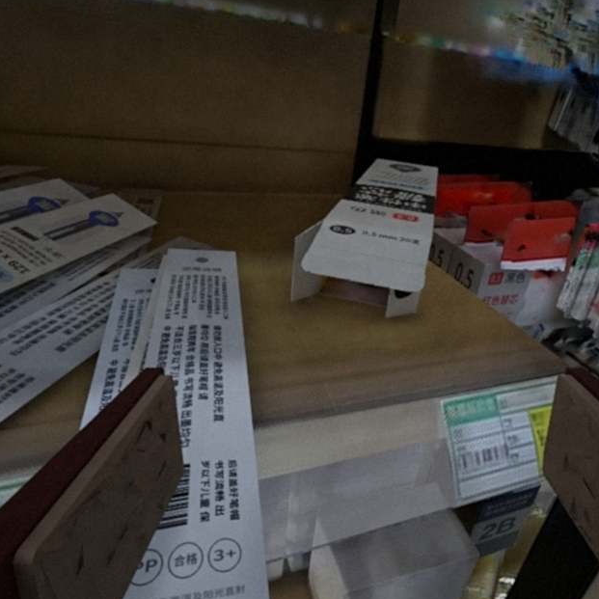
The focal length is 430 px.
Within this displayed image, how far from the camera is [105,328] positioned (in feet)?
0.613

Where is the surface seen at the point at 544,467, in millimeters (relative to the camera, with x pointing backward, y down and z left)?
(-82, 33, -49)

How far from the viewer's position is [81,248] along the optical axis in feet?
0.786

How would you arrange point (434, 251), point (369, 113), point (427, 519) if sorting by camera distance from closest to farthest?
point (427, 519)
point (434, 251)
point (369, 113)

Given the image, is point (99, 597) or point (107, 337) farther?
point (107, 337)

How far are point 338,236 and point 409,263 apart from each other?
37 millimetres

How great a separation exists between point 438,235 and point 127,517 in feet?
1.118

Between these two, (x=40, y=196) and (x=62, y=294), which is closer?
(x=62, y=294)

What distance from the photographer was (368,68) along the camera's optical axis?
38.6cm

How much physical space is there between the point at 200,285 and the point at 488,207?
243mm

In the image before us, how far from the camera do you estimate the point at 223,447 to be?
0.129 m

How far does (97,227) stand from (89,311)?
0.281 ft

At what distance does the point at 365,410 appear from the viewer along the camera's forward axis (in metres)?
0.159

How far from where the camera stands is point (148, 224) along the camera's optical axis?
29.1 cm

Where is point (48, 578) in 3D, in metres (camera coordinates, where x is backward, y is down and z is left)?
(-0.049, 0.029, 0.026)

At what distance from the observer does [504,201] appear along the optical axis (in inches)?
15.24

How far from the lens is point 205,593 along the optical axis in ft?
0.318

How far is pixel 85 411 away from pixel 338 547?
0.200m

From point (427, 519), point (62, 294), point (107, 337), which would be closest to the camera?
point (107, 337)

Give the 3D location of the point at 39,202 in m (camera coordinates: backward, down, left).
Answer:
(-0.255, -0.056, 0.145)

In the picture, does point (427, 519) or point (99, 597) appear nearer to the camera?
point (99, 597)

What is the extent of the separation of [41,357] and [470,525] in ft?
1.045

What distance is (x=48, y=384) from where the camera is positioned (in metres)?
0.156
